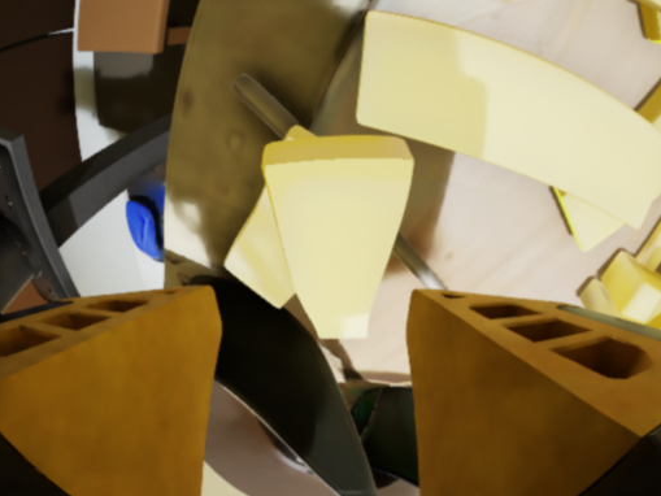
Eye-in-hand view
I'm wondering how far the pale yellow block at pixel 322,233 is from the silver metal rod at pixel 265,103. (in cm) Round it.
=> 4
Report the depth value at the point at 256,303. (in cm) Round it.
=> 14
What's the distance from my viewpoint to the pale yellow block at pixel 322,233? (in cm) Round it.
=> 8
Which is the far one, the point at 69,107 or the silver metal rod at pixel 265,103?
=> point at 69,107
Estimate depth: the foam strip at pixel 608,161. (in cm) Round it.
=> 5
